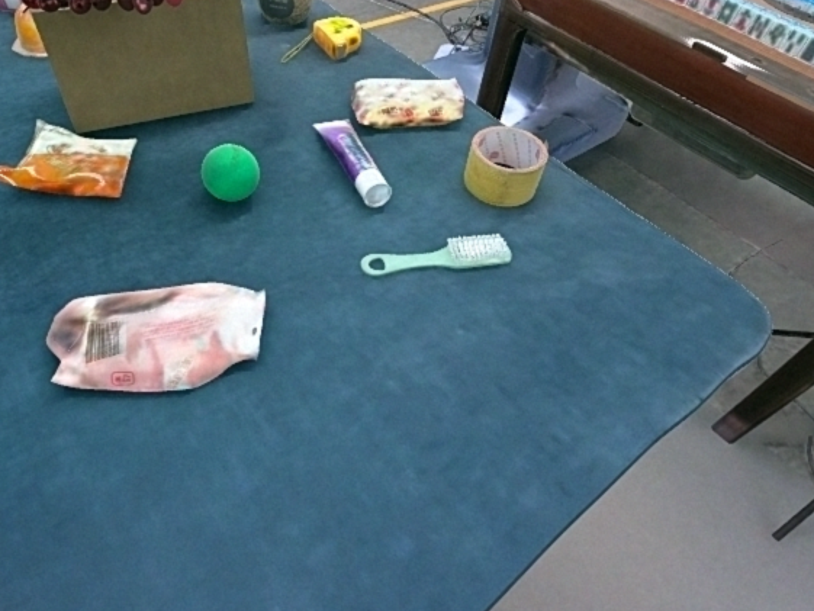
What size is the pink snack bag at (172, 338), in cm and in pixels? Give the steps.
True span ~ 17.5 cm
Endpoints: (52, 352), (260, 328)
Apparent span = sqrt((260 - 52)**2 + (352 - 328)**2) = 209 px
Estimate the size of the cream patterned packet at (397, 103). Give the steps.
True span ~ 15.3 cm
Endpoints: (351, 104), (462, 102)
Apparent span = sqrt((462 - 351)**2 + (104 - 102)**2) = 111 px
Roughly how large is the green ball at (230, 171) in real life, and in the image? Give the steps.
True span ~ 6.3 cm
Endpoints: (210, 192), (250, 152)
Apparent span = sqrt((250 - 210)**2 + (192 - 152)**2) = 57 px
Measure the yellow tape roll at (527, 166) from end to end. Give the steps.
True span ~ 8.9 cm
Endpoints: (468, 154), (541, 178)
Apparent span = sqrt((541 - 468)**2 + (178 - 154)**2) = 77 px
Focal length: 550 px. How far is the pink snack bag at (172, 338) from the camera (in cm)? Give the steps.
Distance = focal length * true span / apparent span = 550 * 17.5 / 209 = 46.1 cm
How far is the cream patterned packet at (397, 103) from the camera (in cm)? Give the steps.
Distance = focal length * true span / apparent span = 550 * 15.3 / 111 = 75.8 cm
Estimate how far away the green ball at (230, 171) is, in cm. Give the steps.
Distance = focal length * true span / apparent span = 550 * 6.3 / 57 = 60.8 cm
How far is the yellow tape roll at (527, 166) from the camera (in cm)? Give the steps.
Distance = focal length * true span / apparent span = 550 * 8.9 / 77 = 63.6 cm
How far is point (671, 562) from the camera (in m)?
1.107
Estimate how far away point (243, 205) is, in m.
0.627
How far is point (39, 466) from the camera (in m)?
0.422
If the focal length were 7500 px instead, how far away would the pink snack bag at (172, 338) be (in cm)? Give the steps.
Distance = focal length * true span / apparent span = 7500 * 17.5 / 209 = 628.0 cm
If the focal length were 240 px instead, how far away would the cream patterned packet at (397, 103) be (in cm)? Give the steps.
Distance = focal length * true span / apparent span = 240 * 15.3 / 111 = 33.1 cm
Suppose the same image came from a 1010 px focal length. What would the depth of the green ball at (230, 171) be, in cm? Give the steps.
Distance = focal length * true span / apparent span = 1010 * 6.3 / 57 = 111.6 cm
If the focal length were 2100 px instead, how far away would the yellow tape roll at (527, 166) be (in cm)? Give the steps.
Distance = focal length * true span / apparent span = 2100 * 8.9 / 77 = 242.7 cm
